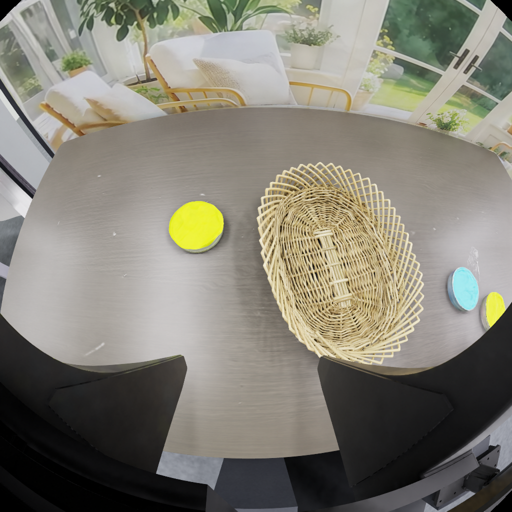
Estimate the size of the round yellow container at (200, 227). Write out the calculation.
Physical span: about 8.9 cm
Edge pixels: (177, 244), (216, 208)
Apparent span = sqrt((216 - 177)^2 + (244 - 208)^2) = 53 px
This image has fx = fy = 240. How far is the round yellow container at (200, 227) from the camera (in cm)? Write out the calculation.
Distance = focal length * physical span / apparent span = 240 * 8.9 / 53 = 40.3 cm
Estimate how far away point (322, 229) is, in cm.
37.9
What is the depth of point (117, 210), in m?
0.42
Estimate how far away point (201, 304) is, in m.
0.35
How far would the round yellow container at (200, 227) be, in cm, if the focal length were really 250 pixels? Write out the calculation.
Distance = focal length * physical span / apparent span = 250 * 8.9 / 53 = 42.0 cm
